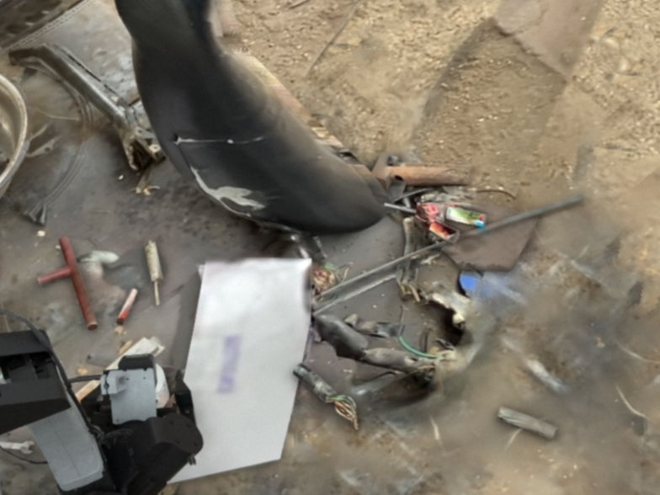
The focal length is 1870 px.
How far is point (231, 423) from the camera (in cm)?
231.7
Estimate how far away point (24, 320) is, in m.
1.94
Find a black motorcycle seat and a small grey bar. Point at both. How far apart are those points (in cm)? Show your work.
Black motorcycle seat: pixel (295, 184), depth ≈ 242.0 cm
Small grey bar: pixel (542, 428), depth ≈ 225.6 cm
Offset across the image ≈ 41.9 cm
Depth offset = 242.0 - 225.6 = 16.4 cm
Total distance = sqrt(offset across the image^2 + depth offset^2) = sqrt(41.9^2 + 16.4^2) = 45.0 cm
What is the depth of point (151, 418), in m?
2.11
